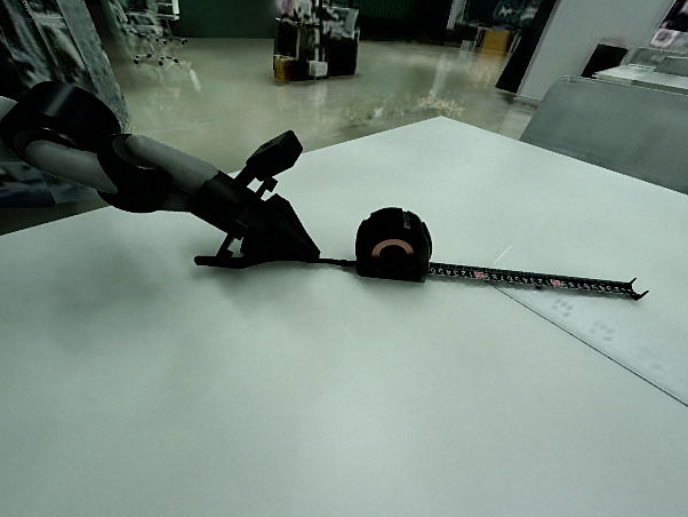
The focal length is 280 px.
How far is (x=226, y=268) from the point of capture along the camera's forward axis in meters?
0.34

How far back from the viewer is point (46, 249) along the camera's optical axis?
0.34m

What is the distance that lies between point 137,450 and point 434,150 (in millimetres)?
731

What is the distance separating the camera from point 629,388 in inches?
10.26

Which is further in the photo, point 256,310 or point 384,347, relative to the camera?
point 256,310

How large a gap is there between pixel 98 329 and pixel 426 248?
1.120 feet

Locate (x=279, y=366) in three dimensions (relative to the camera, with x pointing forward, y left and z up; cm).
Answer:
(25.6, 5.9, -10.0)

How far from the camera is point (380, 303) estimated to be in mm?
317

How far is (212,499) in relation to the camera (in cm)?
18.7

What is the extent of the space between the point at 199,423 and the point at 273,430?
0.192ft

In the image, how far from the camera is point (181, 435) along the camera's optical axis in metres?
0.21

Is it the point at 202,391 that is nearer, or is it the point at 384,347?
the point at 202,391

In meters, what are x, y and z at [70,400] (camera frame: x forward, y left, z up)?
(0.225, 0.219, -0.114)

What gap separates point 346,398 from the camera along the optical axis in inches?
9.40

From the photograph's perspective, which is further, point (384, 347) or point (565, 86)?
point (565, 86)

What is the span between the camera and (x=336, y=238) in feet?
1.31

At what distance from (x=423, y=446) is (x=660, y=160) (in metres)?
1.00
